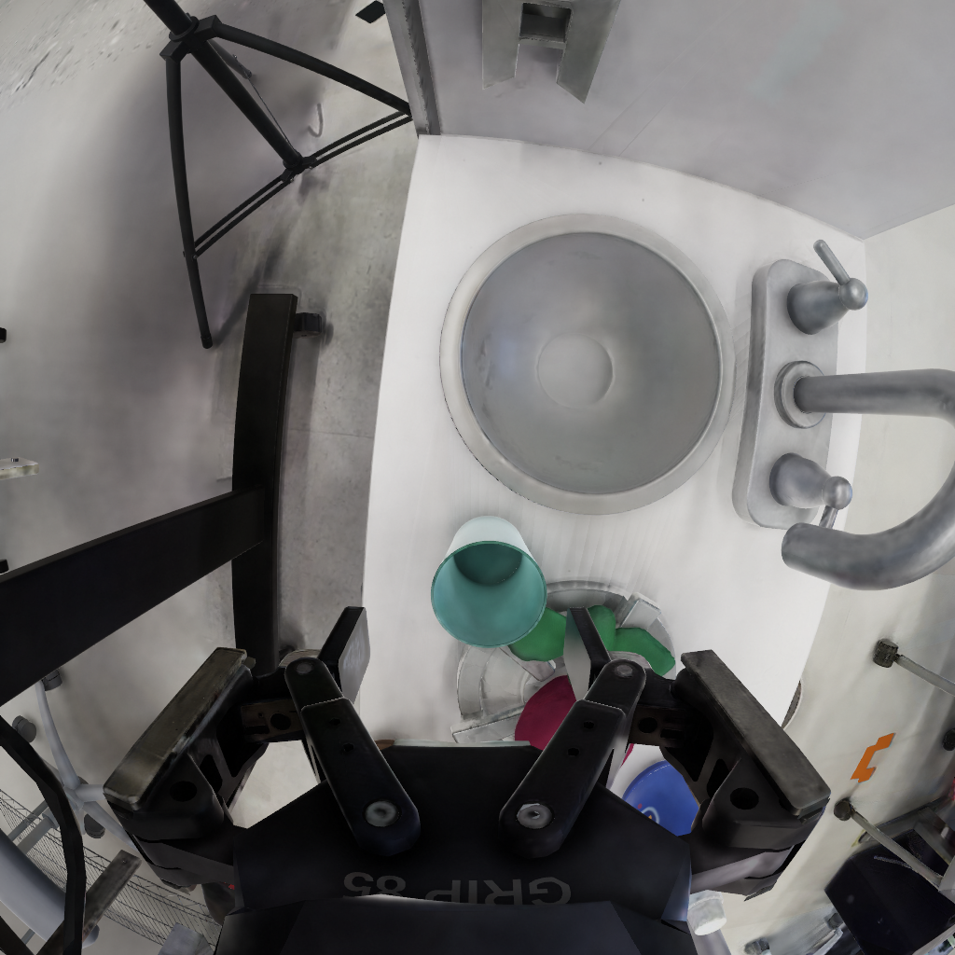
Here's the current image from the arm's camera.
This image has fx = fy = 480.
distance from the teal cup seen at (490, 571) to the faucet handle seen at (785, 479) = 0.168 metres
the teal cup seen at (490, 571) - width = 0.047 metres
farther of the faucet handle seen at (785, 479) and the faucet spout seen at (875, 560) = the faucet handle
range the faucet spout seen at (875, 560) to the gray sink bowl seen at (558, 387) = 0.222 metres
